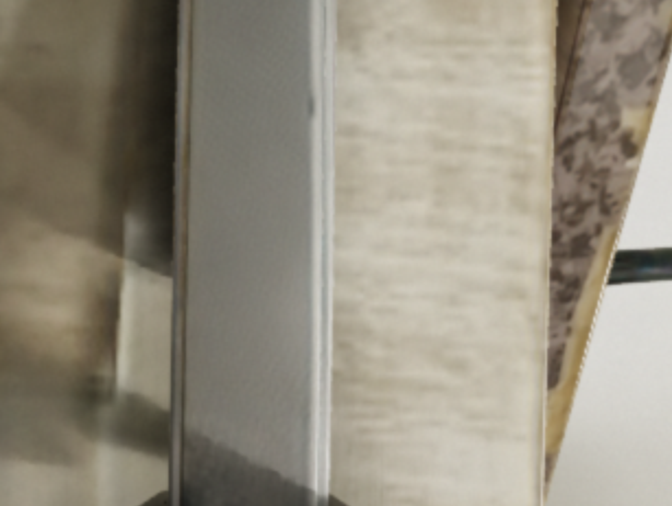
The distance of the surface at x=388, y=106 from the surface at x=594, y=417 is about 666 mm.
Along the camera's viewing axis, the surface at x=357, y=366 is 164 mm out.
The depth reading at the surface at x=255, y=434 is 139 mm.
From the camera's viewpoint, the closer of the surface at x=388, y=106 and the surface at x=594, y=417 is the surface at x=388, y=106.
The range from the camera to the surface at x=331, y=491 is 165 mm.
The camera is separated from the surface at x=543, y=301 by 166 mm.
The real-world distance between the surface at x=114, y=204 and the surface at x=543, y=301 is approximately 69 mm.
